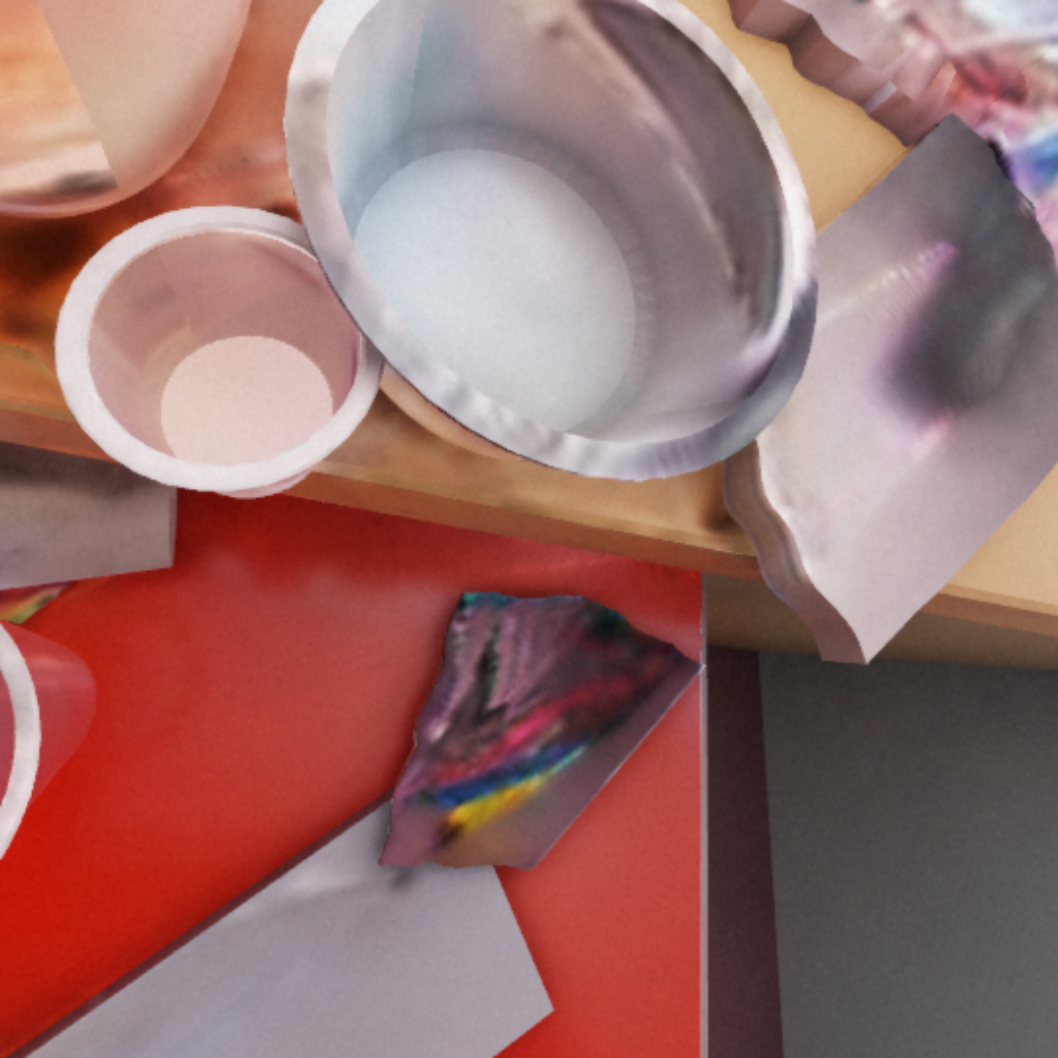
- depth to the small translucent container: 148 mm
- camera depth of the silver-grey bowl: 180 mm
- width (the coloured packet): 101 mm
